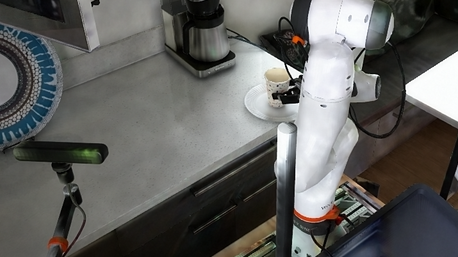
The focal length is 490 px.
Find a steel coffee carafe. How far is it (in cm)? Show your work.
Pixel: (197, 39)
Edges: (182, 38), (226, 31)
Size in the image = sqrt((226 - 182)^2 + (38 - 31)^2) = 45 px
True size: about 16.5 cm
Depth = focal length * true size / size in the image = 490 * 16.5 / 45 = 179.7 cm
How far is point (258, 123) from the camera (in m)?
1.59
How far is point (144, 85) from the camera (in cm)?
175.9
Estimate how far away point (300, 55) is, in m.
2.31
